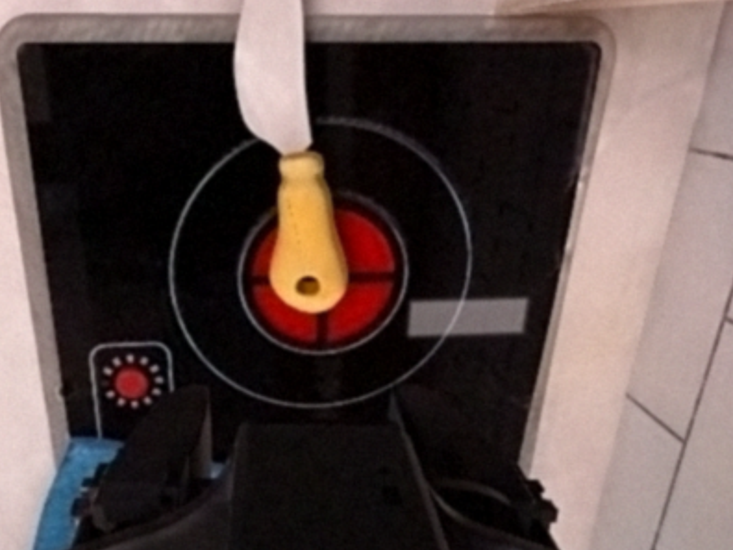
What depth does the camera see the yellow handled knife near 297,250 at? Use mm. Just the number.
204

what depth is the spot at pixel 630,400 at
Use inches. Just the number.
10.9

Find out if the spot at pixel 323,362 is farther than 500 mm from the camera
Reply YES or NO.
NO

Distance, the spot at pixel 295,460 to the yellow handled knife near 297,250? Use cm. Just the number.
11.9

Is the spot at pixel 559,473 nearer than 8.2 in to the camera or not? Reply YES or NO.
NO

